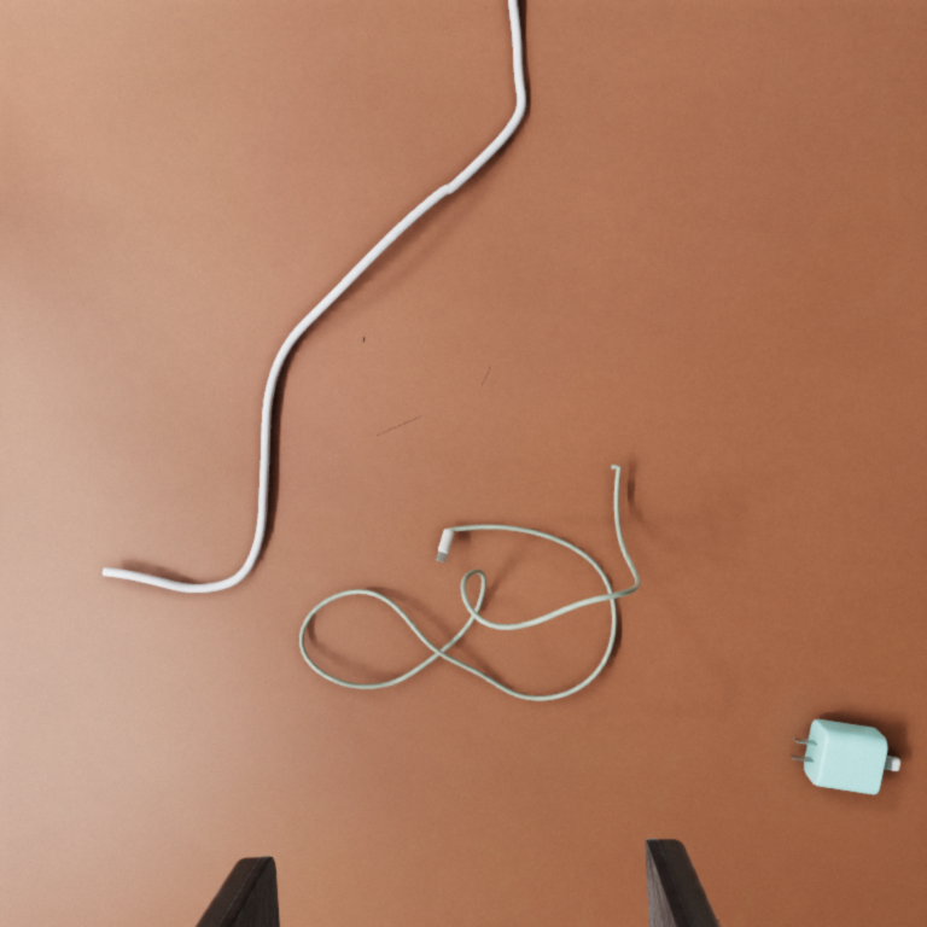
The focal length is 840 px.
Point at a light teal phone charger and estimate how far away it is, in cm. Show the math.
Pixel: (834, 747)
Opposite edges: (841, 789), (851, 724)
Size in pixels = √((851 − 841)² + (789 − 724)²) = 66 px
Actual size ≈ 4.5 cm
Depth = focal length × actual size / size in pixels = 840 × 4.5 / 66 = 57.3 cm
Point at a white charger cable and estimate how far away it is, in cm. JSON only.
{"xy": [611, 596], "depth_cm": 48.1}
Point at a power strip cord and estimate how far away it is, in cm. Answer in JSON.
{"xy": [261, 530], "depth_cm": 60.0}
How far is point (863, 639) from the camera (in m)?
0.594
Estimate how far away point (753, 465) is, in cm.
58.5
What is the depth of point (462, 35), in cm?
56.4
